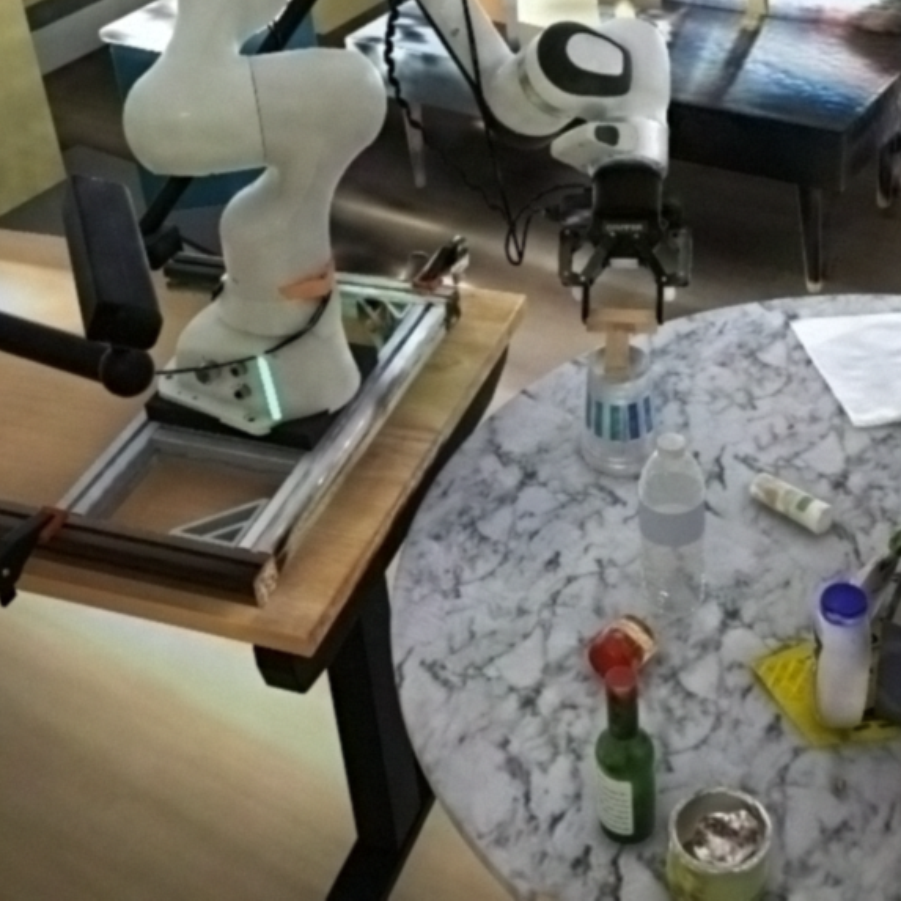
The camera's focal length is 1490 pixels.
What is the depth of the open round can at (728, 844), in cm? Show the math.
Real size ≈ 7.5 cm
Endpoints: (670, 841), (767, 847)
Size in the image = √((767 - 670)² + (847 - 841)²) = 97 px
Depth = focal length × real size / size in the image = 1490 × 7.5 / 97 = 115.2 cm
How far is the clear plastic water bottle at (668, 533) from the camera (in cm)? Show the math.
Real size ≈ 6.2 cm
Endpoints: (640, 533), (706, 533)
Size in the image = 706 - 640 = 66 px
Depth = focal length × real size / size in the image = 1490 × 6.2 / 66 = 140.0 cm
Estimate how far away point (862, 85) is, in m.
3.181
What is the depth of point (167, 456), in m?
1.636
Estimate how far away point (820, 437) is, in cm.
168.1
